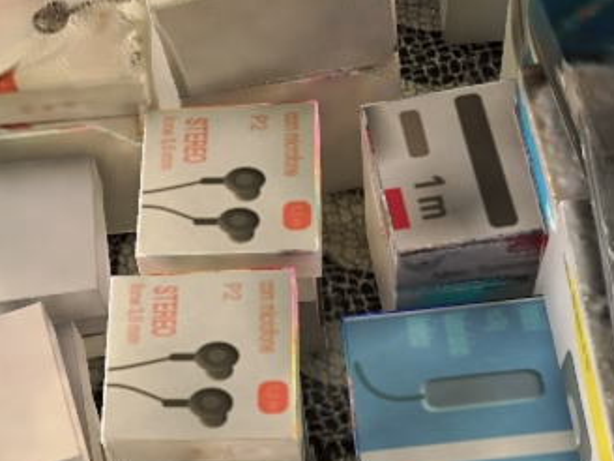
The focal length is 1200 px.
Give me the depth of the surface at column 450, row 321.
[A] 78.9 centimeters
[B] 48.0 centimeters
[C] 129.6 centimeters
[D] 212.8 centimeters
B
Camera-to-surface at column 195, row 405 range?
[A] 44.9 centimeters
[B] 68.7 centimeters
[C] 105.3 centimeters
A
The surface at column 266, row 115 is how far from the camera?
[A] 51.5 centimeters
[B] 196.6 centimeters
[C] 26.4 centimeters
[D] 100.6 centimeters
A
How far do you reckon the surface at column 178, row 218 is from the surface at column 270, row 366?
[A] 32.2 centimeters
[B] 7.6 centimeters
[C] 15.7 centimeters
B
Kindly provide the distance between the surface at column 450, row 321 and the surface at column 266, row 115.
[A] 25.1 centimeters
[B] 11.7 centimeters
B
